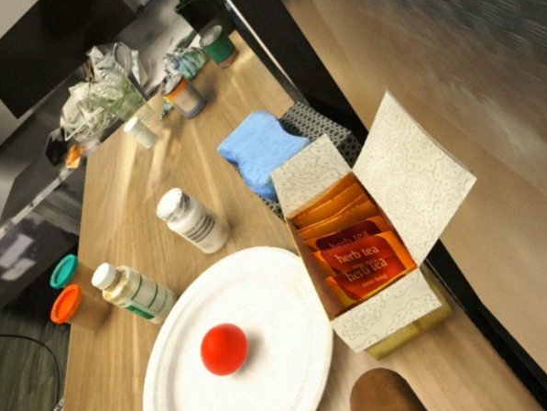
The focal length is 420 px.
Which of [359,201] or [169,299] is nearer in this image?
[359,201]

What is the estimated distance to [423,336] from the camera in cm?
31.4

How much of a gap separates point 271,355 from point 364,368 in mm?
92

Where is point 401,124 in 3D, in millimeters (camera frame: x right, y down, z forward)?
(87, -55, 283)

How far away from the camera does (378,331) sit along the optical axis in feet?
0.786

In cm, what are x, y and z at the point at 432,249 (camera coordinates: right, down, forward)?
(39.7, 10.8, 104.6)

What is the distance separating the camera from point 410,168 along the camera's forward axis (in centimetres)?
27.4

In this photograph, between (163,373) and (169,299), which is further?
(169,299)

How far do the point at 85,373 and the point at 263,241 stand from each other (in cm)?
28.9

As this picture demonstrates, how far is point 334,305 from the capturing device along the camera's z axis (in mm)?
316

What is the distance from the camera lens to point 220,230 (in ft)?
1.660

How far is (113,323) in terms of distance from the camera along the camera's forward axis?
56.1cm

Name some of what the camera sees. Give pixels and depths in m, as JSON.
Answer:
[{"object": "yellow open box", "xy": [414, 161], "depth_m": 0.270}, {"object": "small white bottle", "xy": [136, 124], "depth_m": 0.774}, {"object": "orange lid container", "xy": [93, 308], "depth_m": 0.563}, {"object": "green can", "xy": [226, 48], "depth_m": 0.779}, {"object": "white pill bottle", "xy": [198, 224], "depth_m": 0.483}, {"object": "clear plastic cup", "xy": [124, 94], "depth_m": 0.809}]

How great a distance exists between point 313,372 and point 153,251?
34.4cm

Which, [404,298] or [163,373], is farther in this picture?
[163,373]

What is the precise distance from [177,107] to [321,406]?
0.577 meters

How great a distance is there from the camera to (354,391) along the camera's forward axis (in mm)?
178

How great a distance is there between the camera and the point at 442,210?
245 mm
